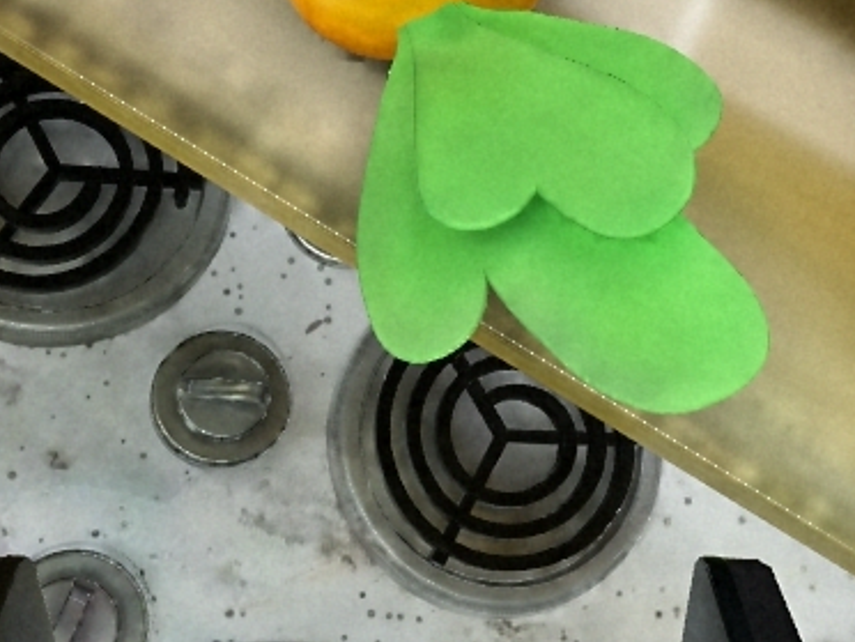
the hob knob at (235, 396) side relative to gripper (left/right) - left
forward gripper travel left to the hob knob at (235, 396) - 22.6 cm
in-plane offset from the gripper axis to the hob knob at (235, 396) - 5.6 cm left, 14.9 cm down
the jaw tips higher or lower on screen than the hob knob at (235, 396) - lower
